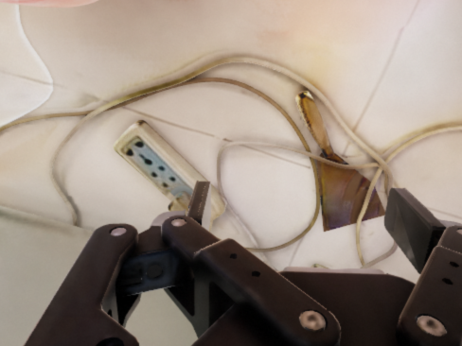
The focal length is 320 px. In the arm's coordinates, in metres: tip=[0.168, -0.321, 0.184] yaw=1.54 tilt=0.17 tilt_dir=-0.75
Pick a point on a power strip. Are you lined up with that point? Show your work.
Power strip: at (156, 161)
Where the gripper would land: (291, 82)
Error right in the image ≈ -0.166 m
Error up in the image ≈ -0.112 m
Image right, in the arm's axes = (cos(yaw), sin(yaw)) = (cos(1.54), sin(1.54)) = (0.031, 1.000)
Image up, in the arm's axes = (-sin(yaw), cos(yaw)) = (-1.000, 0.031)
Move = error right × image right + error up × image up = -0.166 × (0.031, 1.000) + (-0.112) × (-1.000, 0.031) = (0.107, -0.169) m
Target = tip + move = (0.168, -0.321) + (0.107, -0.169) = (0.275, -0.490) m
Length of the move = √(0.107² + (-0.169)²) = 0.200 m
Lined up (within 0.02 m)? 0.200 ≥ 0.02, so no
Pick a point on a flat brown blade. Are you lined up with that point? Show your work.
Flat brown blade: at (344, 208)
Where the gripper would land: (291, 82)
Error right in the image ≈ 0.092 m
Error up in the image ≈ -0.169 m
Image right, in the arm's axes = (cos(yaw), sin(yaw)) = (cos(1.54), sin(1.54)) = (0.031, 1.000)
Image up, in the arm's axes = (-sin(yaw), cos(yaw)) = (-1.000, 0.031)
Move = error right × image right + error up × image up = 0.092 × (0.031, 1.000) + (-0.169) × (-1.000, 0.031) = (0.172, 0.087) m
Target = tip + move = (0.168, -0.321) + (0.172, 0.087) = (0.340, -0.234) m
Length of the move = √(0.172² + 0.087²) = 0.193 m
Lined up (within 0.02 m)? 0.193 ≥ 0.02, so no
